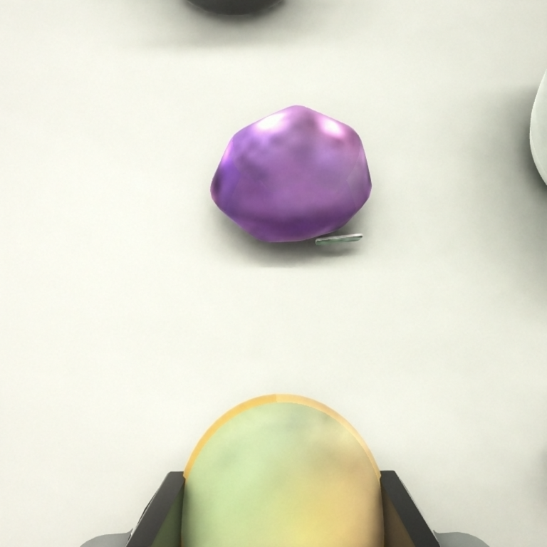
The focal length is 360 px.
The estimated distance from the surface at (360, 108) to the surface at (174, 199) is 136 millimetres.
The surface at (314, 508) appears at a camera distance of 99 millimetres.
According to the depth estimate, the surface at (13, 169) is 223 millimetres from the camera.
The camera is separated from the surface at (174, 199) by 217 millimetres.
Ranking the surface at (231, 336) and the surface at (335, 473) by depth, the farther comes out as the surface at (231, 336).
